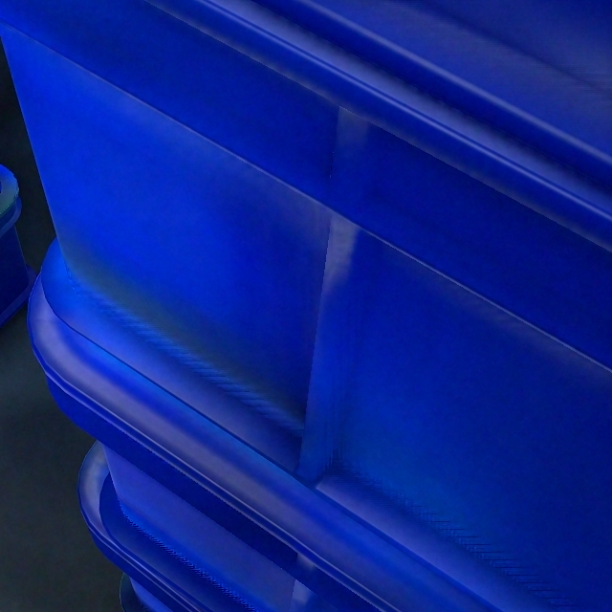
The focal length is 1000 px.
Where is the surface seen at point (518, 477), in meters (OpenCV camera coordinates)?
(0.041, 0.033, 0.192)

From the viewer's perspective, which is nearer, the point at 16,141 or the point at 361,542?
the point at 361,542

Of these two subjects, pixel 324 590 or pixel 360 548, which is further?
pixel 324 590

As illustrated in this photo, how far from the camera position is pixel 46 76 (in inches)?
7.34

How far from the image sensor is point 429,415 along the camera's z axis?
19.5cm

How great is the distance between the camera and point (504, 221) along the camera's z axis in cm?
13.0

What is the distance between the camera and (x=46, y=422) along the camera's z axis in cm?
88.4

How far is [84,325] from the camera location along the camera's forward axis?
0.261 meters

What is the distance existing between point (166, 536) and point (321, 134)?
24.6 centimetres

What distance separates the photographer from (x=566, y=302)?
0.134m

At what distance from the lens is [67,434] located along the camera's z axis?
87.9 cm

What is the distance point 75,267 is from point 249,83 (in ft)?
0.398

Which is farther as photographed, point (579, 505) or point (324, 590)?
point (324, 590)

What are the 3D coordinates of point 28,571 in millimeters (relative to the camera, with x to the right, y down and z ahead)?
(-227, 217, 814)

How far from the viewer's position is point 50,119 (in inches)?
7.81

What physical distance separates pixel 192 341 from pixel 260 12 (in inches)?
4.92

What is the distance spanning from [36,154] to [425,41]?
0.408ft
